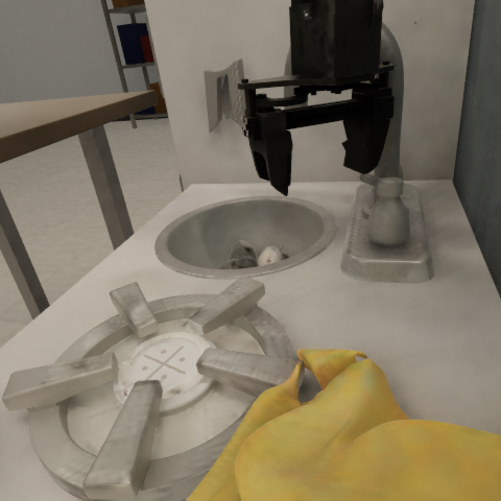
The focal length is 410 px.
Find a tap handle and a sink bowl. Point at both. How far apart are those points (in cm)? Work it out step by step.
Tap handle: pixel (390, 232), depth: about 27.0 cm
Sink bowl: pixel (246, 219), depth: about 43.0 cm
Offset across the image: about 10.3 cm
Depth offset = 43.0 - 27.0 = 16.0 cm
Straight-line distance = sqrt(offset across the image^2 + depth offset^2) = sqrt(10.3^2 + 16.0^2) = 19.0 cm
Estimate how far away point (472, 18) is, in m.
0.350
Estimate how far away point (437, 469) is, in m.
0.102
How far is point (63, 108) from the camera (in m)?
0.510
